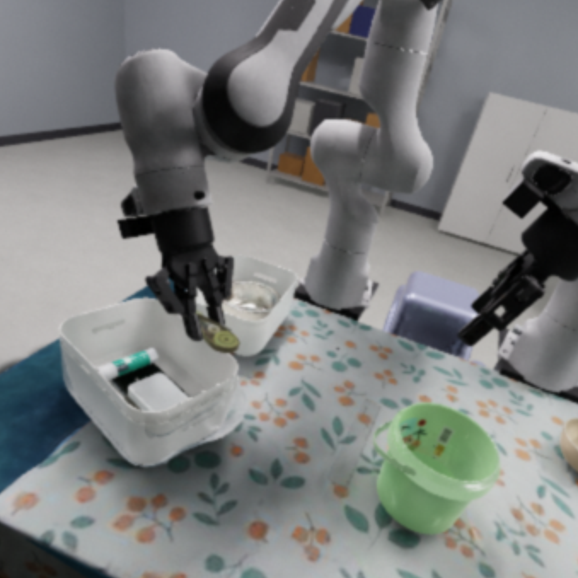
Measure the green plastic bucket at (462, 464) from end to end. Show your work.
Physical span ≈ 17.4 cm
Edges: (383, 505), (475, 421)
Span in pixels = √((475 - 383)² + (505 - 421)²) = 125 px
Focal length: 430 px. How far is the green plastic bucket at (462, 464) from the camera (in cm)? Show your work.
Depth = focal length × physical span / span in pixels = 430 × 17.4 / 125 = 59.9 cm
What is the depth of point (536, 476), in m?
0.715
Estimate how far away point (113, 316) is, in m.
0.687
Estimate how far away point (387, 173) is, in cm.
85.1
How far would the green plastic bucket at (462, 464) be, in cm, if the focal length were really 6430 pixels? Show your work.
Depth = focal length × physical span / span in pixels = 6430 × 17.4 / 125 = 895.1 cm
